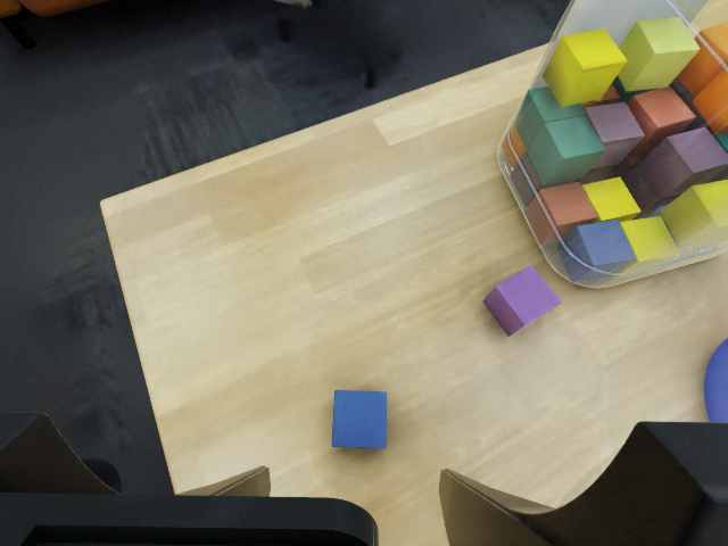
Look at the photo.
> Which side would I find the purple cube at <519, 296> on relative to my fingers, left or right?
right
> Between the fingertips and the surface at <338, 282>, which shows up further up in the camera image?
the surface at <338, 282>
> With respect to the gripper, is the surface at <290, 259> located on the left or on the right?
left
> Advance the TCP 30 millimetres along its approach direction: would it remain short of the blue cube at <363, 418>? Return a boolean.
true
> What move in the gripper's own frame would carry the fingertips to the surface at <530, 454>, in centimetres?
8.9 centimetres to the right, then 4.1 centimetres down, then 4.7 centimetres forward
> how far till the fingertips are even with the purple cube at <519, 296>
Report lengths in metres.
0.086 metres
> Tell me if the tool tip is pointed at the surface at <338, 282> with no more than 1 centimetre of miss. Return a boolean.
false
